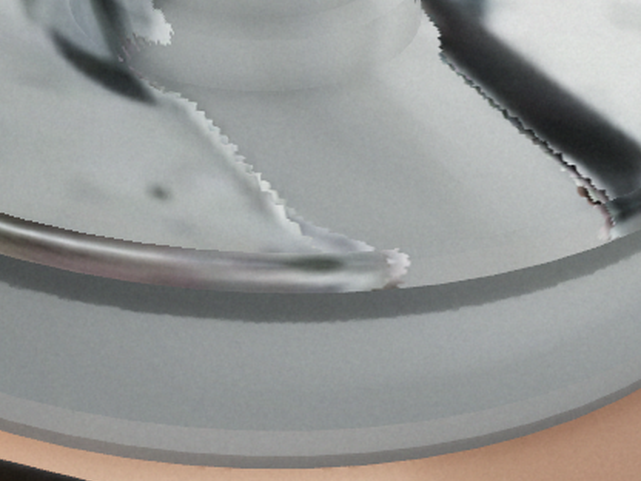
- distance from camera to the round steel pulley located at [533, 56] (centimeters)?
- About 47.9 cm
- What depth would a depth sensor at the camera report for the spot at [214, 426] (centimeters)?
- About 43.6 cm
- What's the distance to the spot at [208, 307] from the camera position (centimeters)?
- About 45.1 cm
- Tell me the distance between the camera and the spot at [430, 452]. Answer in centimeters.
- About 44.2 cm
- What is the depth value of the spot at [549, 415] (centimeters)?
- About 44.7 cm
